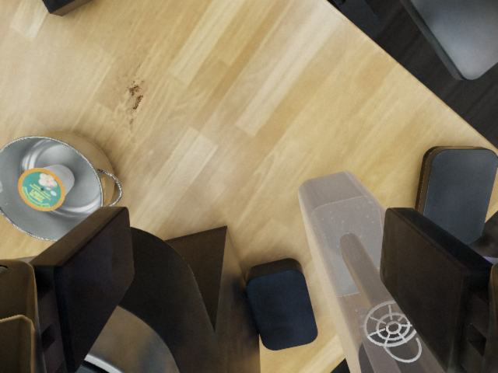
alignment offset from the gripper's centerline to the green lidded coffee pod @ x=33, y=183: 23.9 cm left, 5.4 cm down
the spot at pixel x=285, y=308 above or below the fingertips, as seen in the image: below
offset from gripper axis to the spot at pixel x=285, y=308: 4.5 cm right, 22.9 cm down
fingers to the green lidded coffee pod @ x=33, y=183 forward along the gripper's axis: 28.9 cm
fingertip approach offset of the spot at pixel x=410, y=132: 33.3 cm
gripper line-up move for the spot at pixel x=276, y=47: 2.8 cm right, 9.0 cm up
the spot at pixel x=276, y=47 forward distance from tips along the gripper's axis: 32.3 cm
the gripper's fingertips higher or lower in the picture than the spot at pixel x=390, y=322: higher
